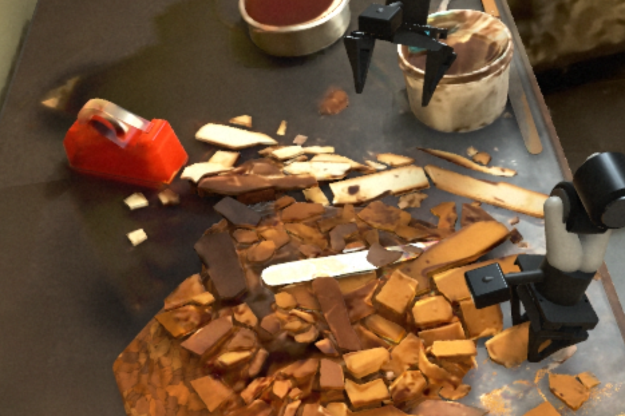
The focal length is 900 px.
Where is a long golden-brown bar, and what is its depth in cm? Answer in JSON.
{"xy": [482, 234], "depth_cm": 119.9}
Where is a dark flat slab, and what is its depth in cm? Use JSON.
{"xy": [220, 261], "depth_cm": 120.0}
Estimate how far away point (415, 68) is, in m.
1.339
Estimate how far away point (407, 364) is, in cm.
107.8
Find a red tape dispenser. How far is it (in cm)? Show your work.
Location: (88, 139)
Edge pixels: (68, 130), (185, 151)
Size in the image = √((185 − 68)² + (151 − 130)²) = 119 px
True size ≈ 18.8 cm
Depth = focal length × true size / size in the image = 900 × 18.8 / 119 = 142.2 cm
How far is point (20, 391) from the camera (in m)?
1.169
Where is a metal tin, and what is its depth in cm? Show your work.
Location: (295, 4)
Edge pixels: (238, 9), (349, 9)
Size in the image = 349 − 238 = 111 px
True size ≈ 20.1 cm
Depth = focal length × true size / size in the image = 900 × 20.1 / 111 = 163.0 cm
